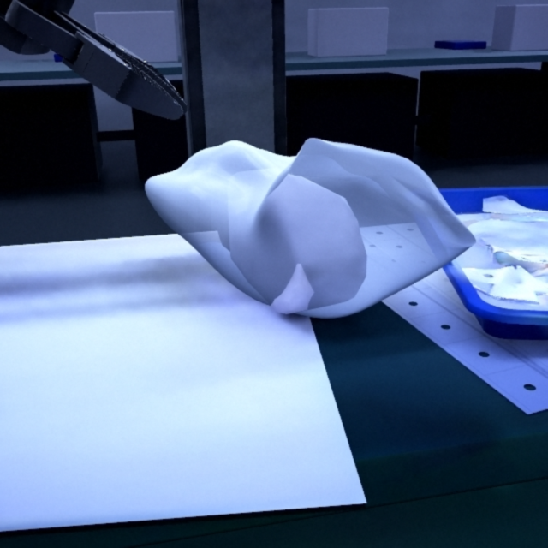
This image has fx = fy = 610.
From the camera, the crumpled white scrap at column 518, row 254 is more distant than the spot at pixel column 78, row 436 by 20.7cm.
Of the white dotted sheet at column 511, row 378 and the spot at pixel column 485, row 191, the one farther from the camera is the spot at pixel column 485, row 191.
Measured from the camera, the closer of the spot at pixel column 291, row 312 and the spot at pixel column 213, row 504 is the spot at pixel column 213, row 504.
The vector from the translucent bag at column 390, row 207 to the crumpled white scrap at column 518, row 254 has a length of 20.3cm.
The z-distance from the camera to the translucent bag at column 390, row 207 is 45.1cm.
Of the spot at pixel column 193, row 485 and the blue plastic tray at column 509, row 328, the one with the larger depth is the blue plastic tray at column 509, row 328.
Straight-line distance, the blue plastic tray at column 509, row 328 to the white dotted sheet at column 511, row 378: 5.2cm.
